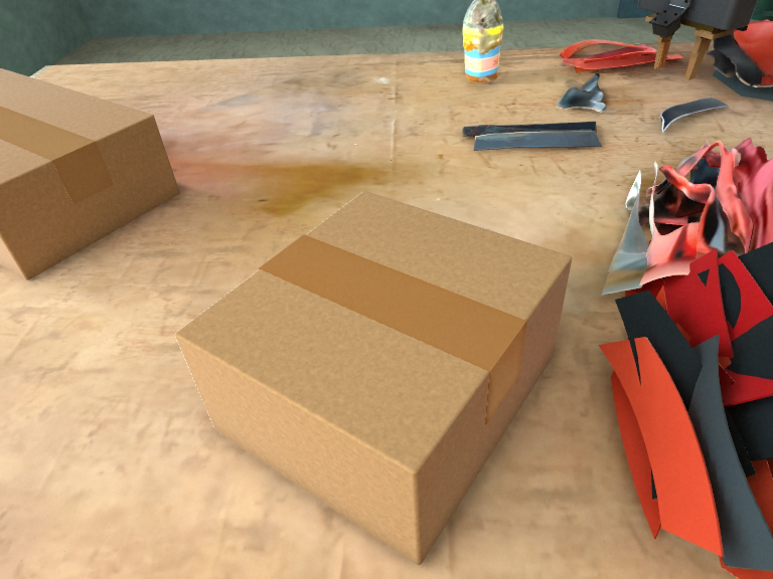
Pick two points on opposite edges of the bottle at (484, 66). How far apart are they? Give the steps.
True span ~ 5.2 cm
Opposite edges: (465, 66), (498, 66)
Apparent span = 498 - 465 = 33 px
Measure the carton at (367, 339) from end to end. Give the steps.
True span ~ 21.7 cm
Opposite edges: (281, 475), (445, 216)
Apparent span = sqrt((445 - 281)**2 + (475 - 216)**2) = 307 px
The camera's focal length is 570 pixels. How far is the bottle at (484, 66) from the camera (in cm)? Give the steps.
Distance from the camera = focal length * true span / apparent span = 570 * 5.2 / 33 = 89.8 cm
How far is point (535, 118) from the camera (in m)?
0.793
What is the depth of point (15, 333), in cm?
51.3
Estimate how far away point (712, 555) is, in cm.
33.0
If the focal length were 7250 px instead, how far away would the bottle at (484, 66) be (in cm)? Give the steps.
Distance from the camera = focal length * true span / apparent span = 7250 * 5.2 / 33 = 1142.4 cm
